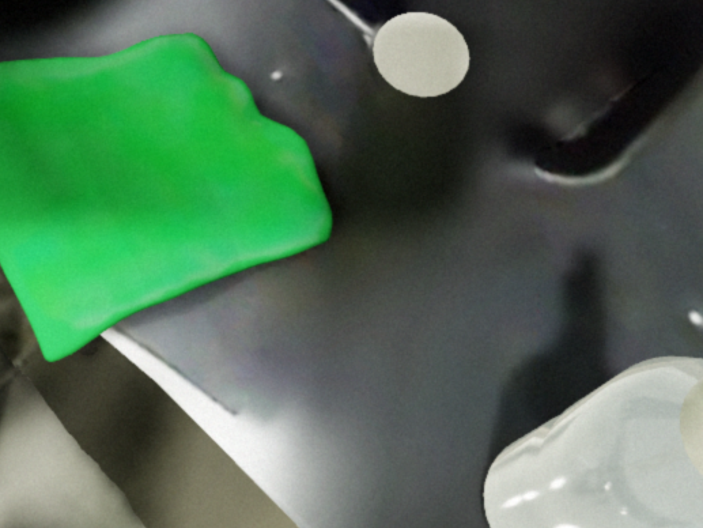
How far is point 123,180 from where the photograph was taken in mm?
352

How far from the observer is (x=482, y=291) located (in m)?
0.381

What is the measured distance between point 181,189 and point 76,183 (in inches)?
1.45

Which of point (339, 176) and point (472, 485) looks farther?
point (339, 176)

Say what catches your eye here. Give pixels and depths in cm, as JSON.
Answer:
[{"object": "green cloth", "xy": [105, 244], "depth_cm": 34.1}]

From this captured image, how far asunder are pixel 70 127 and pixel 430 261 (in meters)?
0.143

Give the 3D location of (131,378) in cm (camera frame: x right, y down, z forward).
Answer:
(-17.9, 9.3, 79.9)

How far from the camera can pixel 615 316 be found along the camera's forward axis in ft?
1.286

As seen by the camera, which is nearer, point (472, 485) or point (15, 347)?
point (472, 485)

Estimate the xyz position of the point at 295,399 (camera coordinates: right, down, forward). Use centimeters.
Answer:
(-2.0, 4.8, 35.2)

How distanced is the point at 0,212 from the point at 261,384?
11.1 cm

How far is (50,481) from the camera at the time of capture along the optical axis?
771mm

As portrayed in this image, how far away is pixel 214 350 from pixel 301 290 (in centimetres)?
4.1

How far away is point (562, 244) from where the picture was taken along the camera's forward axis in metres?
0.394

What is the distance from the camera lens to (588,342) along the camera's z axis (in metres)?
0.386

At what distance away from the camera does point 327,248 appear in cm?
37.7

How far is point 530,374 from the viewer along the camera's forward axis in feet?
1.239
